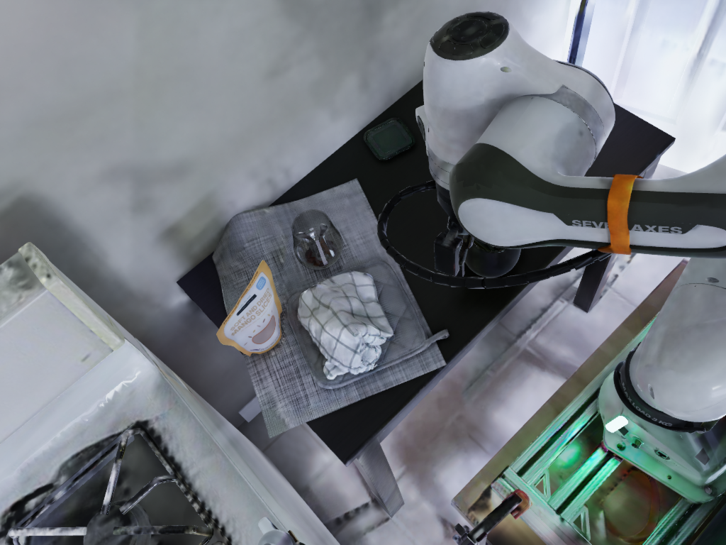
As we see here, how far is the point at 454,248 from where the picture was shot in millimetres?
747

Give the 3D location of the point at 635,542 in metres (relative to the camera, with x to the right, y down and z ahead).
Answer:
(0.403, 0.399, 0.967)

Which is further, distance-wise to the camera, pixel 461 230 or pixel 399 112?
pixel 399 112

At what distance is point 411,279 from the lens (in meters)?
1.223

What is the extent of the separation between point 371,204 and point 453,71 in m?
0.752

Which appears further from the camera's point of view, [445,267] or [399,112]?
[399,112]

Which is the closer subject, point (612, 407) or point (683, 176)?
point (683, 176)

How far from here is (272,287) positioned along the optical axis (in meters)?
1.127

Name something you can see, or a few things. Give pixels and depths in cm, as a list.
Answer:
- white checkered cloth [360, 317]: 112.9 cm
- green square lid [401, 138]: 138.1 cm

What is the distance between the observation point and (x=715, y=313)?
666mm

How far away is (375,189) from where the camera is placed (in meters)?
1.332

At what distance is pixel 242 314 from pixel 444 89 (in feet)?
1.972

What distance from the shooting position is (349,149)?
54.79 inches

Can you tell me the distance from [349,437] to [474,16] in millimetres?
731

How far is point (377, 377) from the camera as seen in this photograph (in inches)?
44.80

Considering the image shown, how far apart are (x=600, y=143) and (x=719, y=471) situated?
0.599 m

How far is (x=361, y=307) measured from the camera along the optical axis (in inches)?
45.29

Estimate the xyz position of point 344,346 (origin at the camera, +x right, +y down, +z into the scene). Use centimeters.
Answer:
(-3.1, 12.4, 109.3)
